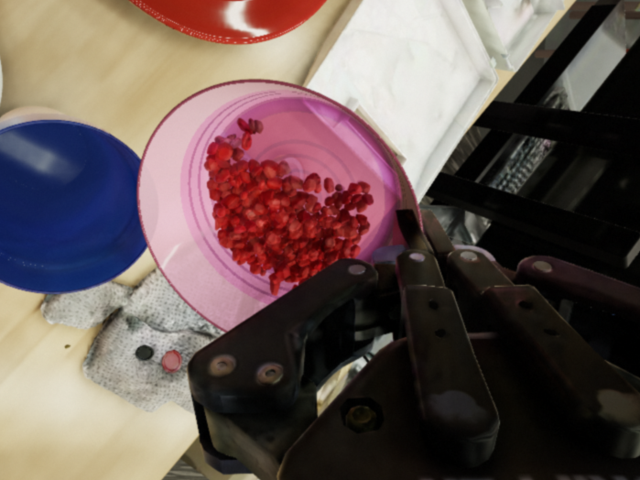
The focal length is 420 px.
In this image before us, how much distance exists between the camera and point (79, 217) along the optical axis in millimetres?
282

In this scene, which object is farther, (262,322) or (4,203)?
(4,203)

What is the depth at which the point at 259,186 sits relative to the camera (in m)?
0.191

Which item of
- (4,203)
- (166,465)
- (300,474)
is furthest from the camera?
(166,465)

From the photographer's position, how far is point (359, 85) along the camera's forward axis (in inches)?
17.79

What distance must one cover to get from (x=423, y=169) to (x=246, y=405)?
0.518m

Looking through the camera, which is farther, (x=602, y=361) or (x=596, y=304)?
(x=596, y=304)

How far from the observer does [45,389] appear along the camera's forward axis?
37.8 centimetres

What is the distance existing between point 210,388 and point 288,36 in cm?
38.1

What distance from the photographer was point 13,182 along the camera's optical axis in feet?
0.993

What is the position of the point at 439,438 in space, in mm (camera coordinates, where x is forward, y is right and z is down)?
(65, 19, 31)

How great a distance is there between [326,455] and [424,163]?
20.84 inches

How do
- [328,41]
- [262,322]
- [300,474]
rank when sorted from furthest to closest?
[328,41]
[262,322]
[300,474]

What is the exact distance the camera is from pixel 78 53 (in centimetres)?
30.1

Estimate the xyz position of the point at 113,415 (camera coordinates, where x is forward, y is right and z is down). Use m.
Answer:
(0.430, -0.215, 0.183)

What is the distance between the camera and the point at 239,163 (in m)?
0.198

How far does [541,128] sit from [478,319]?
3.601 feet

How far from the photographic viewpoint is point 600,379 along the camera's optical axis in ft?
0.237

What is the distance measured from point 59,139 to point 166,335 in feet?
0.650

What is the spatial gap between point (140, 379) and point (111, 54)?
0.289m

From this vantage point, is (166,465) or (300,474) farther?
(166,465)

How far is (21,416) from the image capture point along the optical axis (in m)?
0.374

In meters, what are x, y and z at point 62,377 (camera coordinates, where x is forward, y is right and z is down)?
(0.383, -0.240, 0.128)
